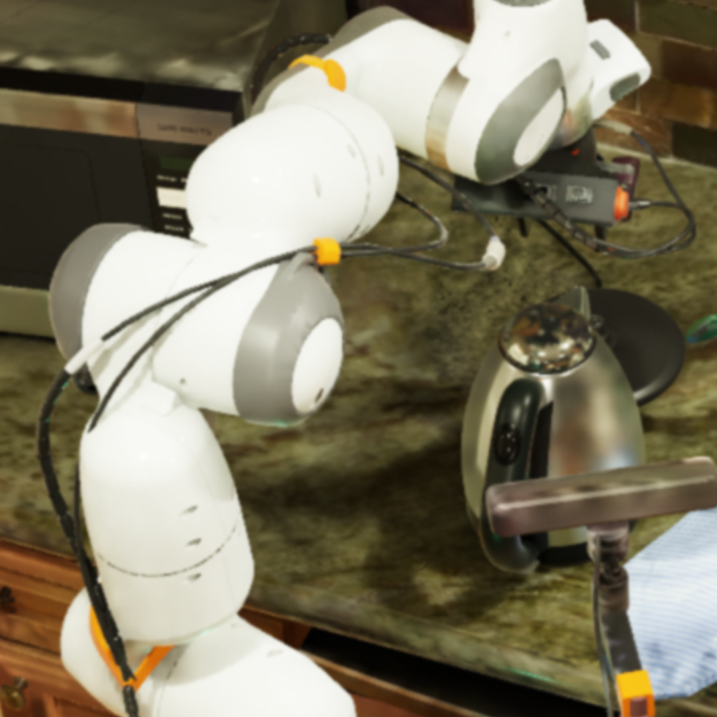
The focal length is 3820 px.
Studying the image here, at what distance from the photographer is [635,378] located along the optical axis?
3.42m

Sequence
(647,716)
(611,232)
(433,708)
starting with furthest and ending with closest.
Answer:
(611,232) > (433,708) > (647,716)

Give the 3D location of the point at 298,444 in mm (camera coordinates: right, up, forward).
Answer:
(-54, -77, 3415)

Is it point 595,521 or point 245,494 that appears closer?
point 595,521

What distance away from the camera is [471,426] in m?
3.23

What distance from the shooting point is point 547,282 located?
3546mm

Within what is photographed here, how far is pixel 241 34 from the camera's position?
3.35 m

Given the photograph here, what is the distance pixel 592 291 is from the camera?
3.51 m

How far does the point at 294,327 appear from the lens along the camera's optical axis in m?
2.63

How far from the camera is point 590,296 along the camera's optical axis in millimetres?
3506

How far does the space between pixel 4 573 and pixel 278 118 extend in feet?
2.87

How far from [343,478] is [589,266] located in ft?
1.12

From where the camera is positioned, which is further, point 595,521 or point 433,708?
point 433,708

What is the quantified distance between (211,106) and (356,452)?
345 millimetres

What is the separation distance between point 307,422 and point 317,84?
0.64 metres

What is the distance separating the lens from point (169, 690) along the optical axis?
283.5 cm

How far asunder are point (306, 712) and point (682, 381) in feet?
2.50

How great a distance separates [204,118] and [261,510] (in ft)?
1.15

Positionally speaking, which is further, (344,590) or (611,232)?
(611,232)

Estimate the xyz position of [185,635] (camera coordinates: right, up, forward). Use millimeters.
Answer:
(-125, -200, 2756)

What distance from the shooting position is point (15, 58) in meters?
3.35

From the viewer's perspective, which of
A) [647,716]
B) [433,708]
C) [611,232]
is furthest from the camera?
[611,232]

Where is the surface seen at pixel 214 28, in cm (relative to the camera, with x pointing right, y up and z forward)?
(-12.6, 28.9, 335.9)
